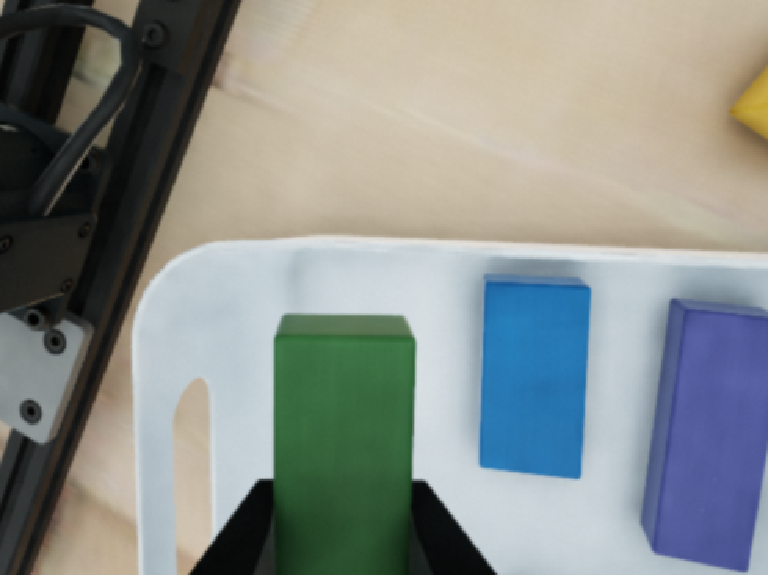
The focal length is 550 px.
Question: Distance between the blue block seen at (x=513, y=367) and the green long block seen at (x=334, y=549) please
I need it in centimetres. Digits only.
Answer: 8.9

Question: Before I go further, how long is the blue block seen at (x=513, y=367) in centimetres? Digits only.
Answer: 6.2

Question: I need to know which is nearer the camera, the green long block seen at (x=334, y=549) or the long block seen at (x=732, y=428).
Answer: green long block

